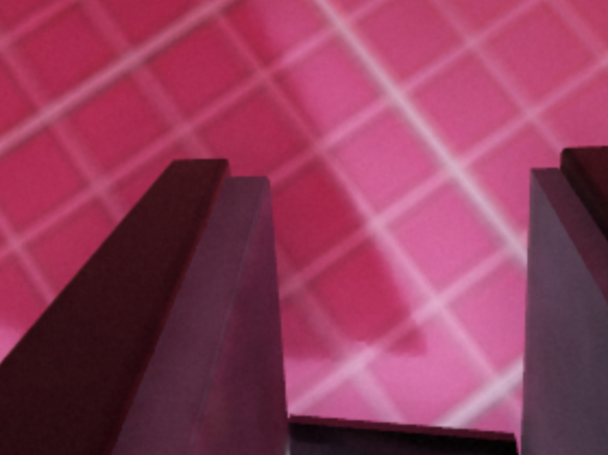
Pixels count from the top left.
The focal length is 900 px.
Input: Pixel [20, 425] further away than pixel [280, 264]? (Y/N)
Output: N
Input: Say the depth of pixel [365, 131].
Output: 94 mm
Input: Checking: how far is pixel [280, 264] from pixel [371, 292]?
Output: 10 mm
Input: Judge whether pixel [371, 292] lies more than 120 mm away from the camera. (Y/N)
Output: N
